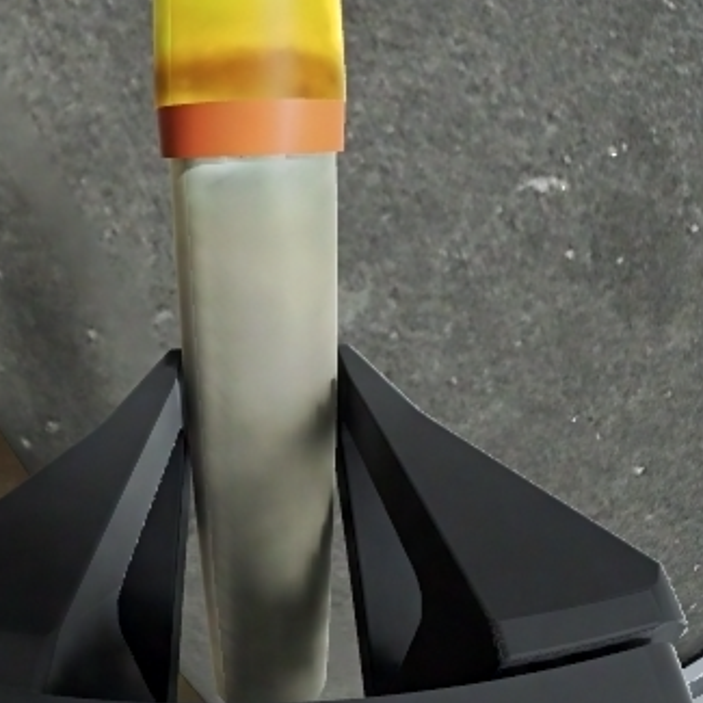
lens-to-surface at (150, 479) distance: 7.6 centimeters
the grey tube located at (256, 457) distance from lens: 9.5 centimeters
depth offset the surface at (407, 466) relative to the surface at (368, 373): -2.9 centimeters
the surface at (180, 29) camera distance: 7.3 centimeters
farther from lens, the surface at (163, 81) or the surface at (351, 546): the surface at (351, 546)
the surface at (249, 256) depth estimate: 8.4 centimeters
